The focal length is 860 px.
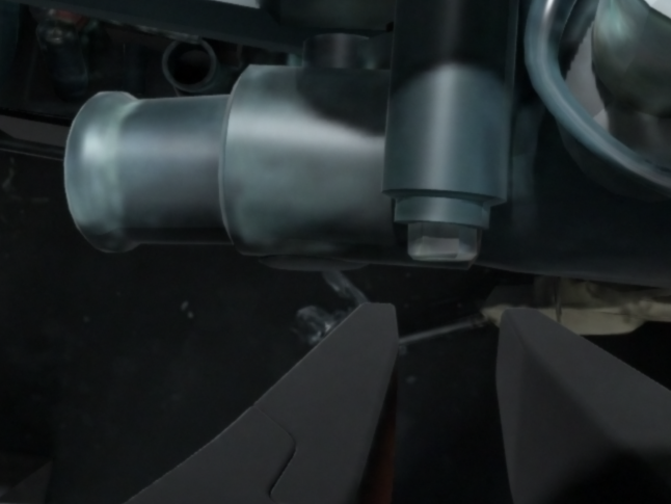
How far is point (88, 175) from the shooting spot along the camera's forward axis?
124 mm

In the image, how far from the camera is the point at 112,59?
0.694 meters

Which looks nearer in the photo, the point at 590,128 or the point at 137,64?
the point at 590,128

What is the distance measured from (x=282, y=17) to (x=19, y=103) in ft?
1.940

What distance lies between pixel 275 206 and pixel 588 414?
0.055 metres

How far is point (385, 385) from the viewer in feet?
0.261

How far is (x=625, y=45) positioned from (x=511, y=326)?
35 millimetres

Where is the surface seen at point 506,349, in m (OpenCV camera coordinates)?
(0.020, 0.011, 0.101)

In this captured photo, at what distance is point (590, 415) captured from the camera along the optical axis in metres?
0.074

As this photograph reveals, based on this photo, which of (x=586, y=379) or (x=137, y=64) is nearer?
(x=586, y=379)

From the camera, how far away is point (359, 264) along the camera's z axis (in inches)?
5.15

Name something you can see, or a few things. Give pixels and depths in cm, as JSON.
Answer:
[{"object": "grey engine component", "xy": [622, 110], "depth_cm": 8.8}]

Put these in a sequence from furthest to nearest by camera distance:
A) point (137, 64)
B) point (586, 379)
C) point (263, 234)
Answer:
point (137, 64) → point (263, 234) → point (586, 379)

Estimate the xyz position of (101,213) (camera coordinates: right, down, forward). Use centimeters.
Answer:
(-3.5, -0.6, 12.6)

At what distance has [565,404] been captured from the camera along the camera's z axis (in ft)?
0.261

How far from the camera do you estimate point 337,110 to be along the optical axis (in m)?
0.115

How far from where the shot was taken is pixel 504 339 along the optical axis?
4.05 inches

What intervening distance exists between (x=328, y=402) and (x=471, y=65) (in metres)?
0.046
